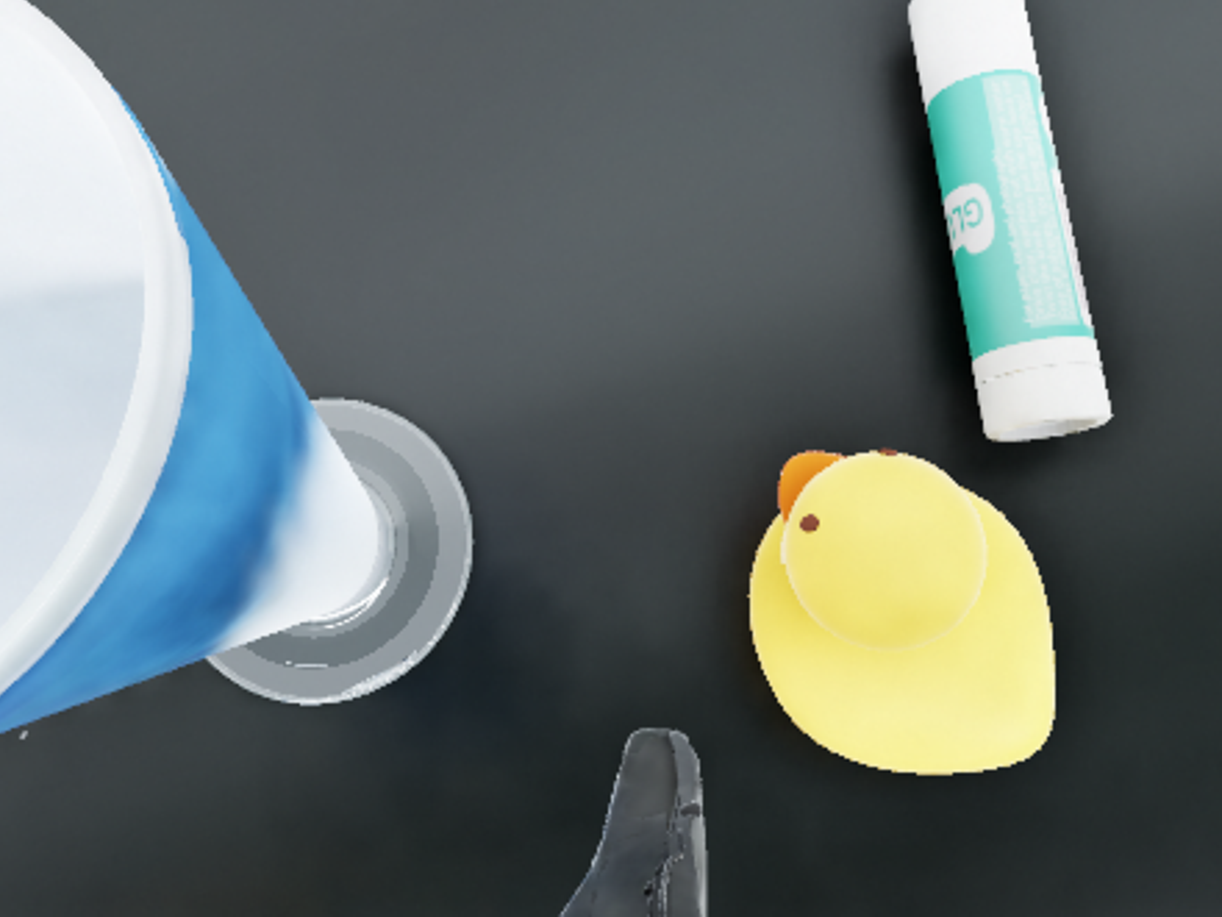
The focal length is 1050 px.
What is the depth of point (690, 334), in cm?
18.6
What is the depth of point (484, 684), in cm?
17.2
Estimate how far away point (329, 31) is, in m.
0.202
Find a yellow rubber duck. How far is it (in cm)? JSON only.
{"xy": [912, 665], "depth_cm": 15.0}
